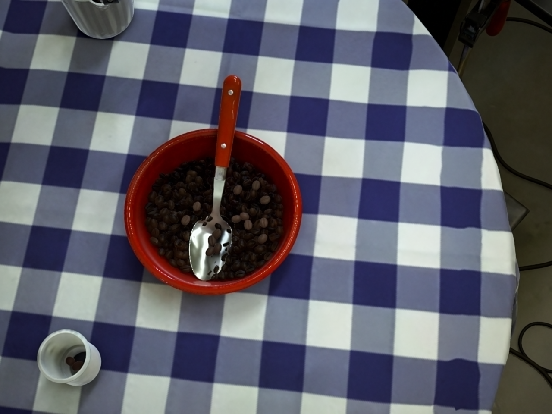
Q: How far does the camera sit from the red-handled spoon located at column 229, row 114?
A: 688 millimeters.
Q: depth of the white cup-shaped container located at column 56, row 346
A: 643 millimeters.
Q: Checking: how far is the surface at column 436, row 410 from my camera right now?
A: 668 millimeters.
